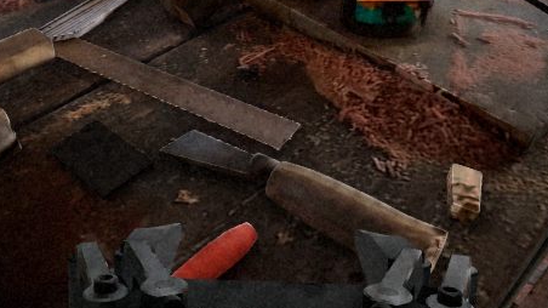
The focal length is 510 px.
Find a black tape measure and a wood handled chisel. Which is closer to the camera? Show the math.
Black tape measure: at (393, 13), depth ~ 50.4 cm
Wood handled chisel: at (320, 201), depth ~ 35.1 cm
Comparison: 35.1 < 50.4
Answer: wood handled chisel
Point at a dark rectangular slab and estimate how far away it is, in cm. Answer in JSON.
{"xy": [114, 154], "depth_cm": 43.3}
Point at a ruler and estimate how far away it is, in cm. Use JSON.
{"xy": [277, 136], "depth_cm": 44.7}
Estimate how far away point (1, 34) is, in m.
0.59
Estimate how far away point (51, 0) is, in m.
0.65
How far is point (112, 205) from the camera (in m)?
0.40
